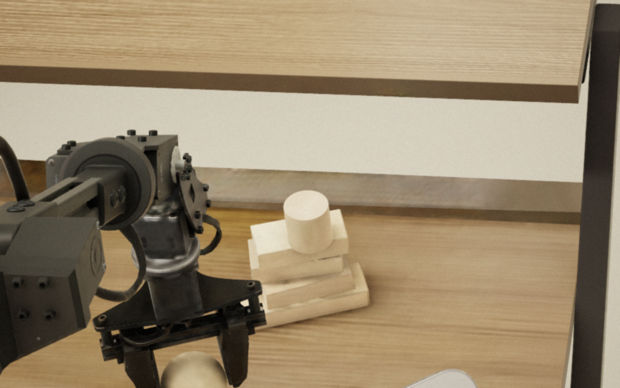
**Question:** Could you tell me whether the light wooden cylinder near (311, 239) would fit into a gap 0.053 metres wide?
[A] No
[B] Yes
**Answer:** [B] Yes

